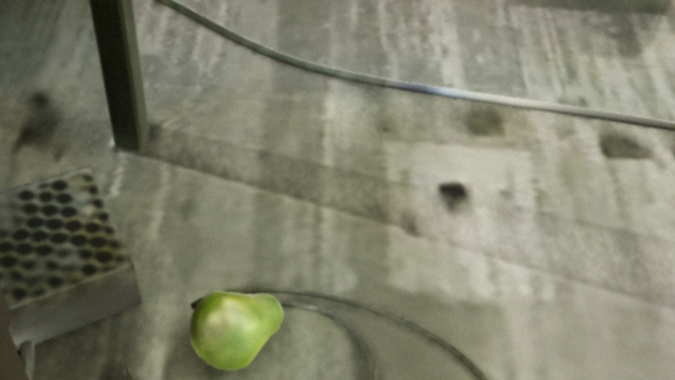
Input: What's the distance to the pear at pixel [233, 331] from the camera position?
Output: About 27.1 inches
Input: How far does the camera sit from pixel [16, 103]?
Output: About 36.8 inches
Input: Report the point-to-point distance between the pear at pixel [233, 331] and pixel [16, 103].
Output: About 16.9 inches
